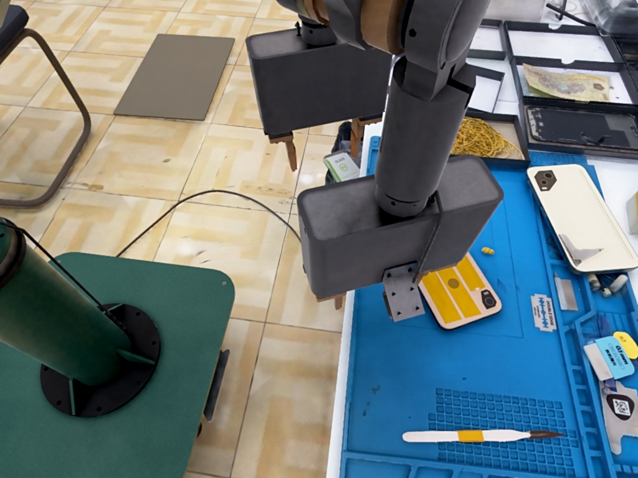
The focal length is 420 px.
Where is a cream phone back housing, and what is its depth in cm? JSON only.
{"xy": [568, 191], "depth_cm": 52.1}
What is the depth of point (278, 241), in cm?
138.9
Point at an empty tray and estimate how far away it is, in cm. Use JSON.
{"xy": [542, 42], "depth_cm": 73.3}
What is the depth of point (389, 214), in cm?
28.4
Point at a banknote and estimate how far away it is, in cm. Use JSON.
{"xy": [567, 85], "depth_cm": 65.6}
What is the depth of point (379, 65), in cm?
42.0
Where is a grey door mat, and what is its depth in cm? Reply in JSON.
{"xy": [182, 69], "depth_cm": 189.3}
